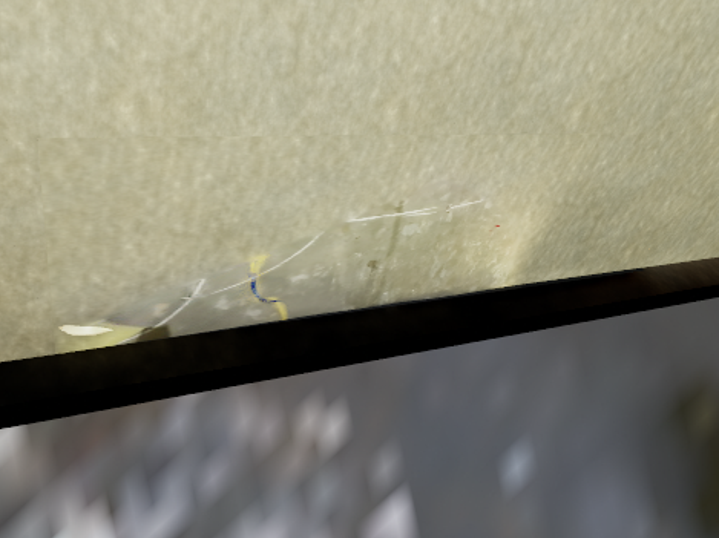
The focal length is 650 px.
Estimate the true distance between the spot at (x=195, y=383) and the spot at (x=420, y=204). ~2.7 ft
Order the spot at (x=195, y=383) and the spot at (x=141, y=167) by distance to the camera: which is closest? The spot at (x=141, y=167), I think.
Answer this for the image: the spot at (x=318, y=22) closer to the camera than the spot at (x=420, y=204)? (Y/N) Y
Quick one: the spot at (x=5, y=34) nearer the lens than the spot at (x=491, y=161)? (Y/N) Y
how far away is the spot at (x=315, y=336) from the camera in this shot Roughly 6.5 ft from the viewpoint.
